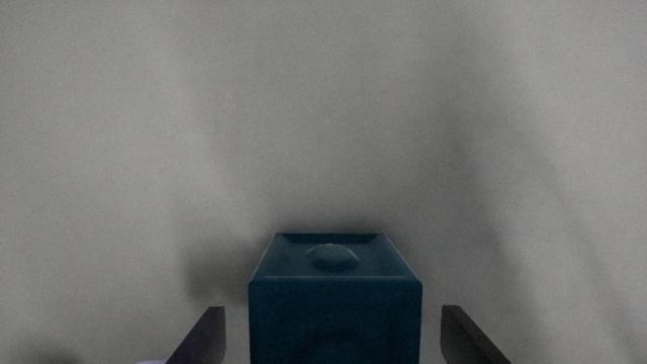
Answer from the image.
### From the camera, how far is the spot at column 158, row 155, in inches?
5.3 in

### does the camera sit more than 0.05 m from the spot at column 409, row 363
Yes

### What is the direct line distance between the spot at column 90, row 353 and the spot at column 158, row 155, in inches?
4.3 in

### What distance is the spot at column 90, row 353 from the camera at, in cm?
14.7 cm

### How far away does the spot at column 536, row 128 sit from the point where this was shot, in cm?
13.5 cm

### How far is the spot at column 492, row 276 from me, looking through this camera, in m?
0.144 m

